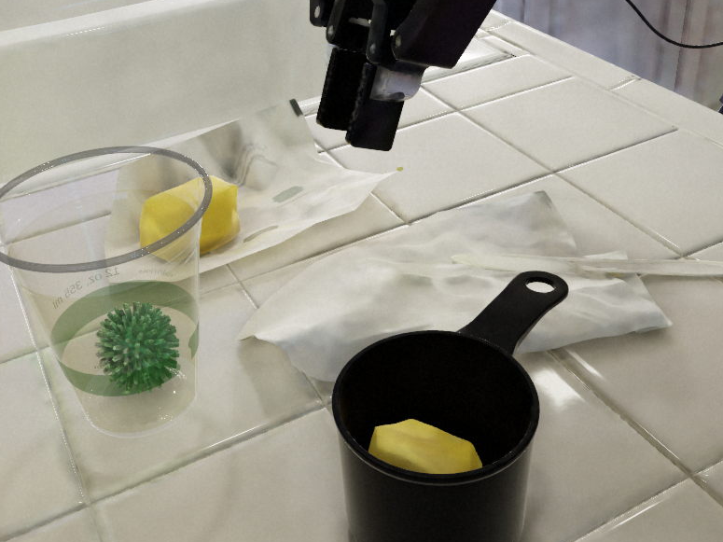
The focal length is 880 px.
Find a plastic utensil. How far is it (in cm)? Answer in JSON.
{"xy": [519, 265], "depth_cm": 48.0}
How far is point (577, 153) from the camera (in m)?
0.597
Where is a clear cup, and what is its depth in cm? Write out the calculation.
Pixel: (48, 239)
Opposite edges: (62, 156), (198, 380)
Apparent span = √((198 - 62)² + (380 - 156)²) = 262 px
Actual span ≈ 11.8 cm
Distance from the camera = focal length × actual span / apparent span = 880 × 11.8 / 262 = 39.6 cm
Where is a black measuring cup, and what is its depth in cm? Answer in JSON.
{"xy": [451, 378], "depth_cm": 36.1}
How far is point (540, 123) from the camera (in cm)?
63.7
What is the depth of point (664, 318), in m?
0.433
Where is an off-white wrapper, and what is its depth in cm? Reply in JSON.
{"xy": [272, 209], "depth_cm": 55.5}
